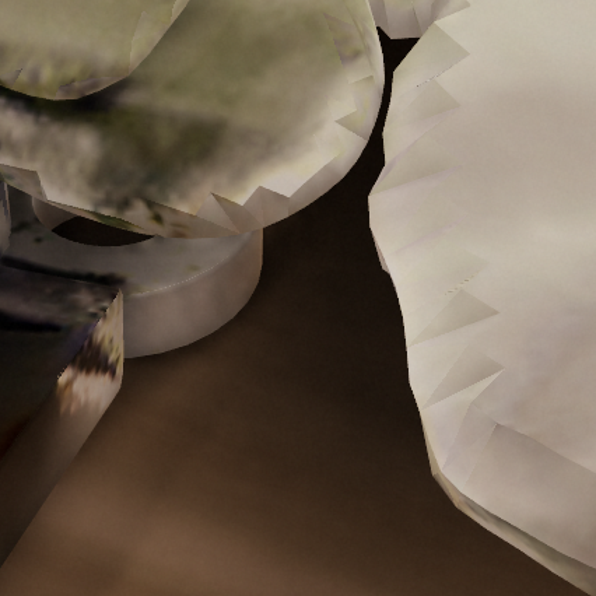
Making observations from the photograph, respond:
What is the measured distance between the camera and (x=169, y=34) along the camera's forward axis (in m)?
0.46

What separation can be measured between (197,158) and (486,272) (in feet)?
0.17

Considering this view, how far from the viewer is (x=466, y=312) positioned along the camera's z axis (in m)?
0.43

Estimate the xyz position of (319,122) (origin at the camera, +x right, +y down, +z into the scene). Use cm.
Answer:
(0.3, -2.6, 45.7)

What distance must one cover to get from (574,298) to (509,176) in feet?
0.09

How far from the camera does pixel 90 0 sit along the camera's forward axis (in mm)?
448

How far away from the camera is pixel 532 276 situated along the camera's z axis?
43.1 cm

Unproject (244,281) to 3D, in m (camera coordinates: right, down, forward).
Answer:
(-0.009, -0.003, 0.519)

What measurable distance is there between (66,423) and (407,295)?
7.3 cm

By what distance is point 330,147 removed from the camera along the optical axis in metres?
0.46

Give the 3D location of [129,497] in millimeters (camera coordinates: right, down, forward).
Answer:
(-27, 32, 485)

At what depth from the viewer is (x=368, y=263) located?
0.53 m

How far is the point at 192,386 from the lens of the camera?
0.51 metres

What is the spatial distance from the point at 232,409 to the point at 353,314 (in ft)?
0.11

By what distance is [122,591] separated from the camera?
46.9 cm

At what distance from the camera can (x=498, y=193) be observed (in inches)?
17.50
